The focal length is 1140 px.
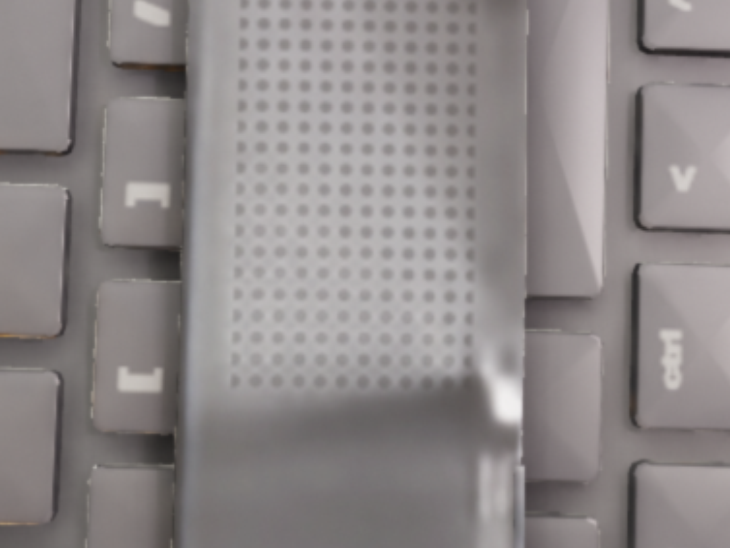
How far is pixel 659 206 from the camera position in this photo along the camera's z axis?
0.129 metres

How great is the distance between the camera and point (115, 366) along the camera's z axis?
125mm

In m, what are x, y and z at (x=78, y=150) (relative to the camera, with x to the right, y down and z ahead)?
(-0.032, -0.014, 0.128)

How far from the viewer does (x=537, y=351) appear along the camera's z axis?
0.127 meters

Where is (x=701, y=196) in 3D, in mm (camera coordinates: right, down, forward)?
(38, -9, 129)

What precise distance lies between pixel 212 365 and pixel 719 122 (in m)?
0.063

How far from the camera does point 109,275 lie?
128 millimetres

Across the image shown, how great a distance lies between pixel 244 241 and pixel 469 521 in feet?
0.127

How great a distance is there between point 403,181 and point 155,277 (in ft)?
0.098

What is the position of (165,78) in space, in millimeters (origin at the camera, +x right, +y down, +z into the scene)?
(-23, -22, 129)

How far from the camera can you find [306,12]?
0.125 metres

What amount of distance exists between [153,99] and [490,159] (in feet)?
0.124

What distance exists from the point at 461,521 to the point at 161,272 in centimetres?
4.3

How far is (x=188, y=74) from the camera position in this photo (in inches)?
4.89

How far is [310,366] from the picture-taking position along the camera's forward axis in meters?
0.123

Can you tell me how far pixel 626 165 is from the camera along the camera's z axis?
0.430 ft

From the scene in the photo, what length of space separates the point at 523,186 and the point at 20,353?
5.9 cm

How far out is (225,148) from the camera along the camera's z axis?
0.124 metres
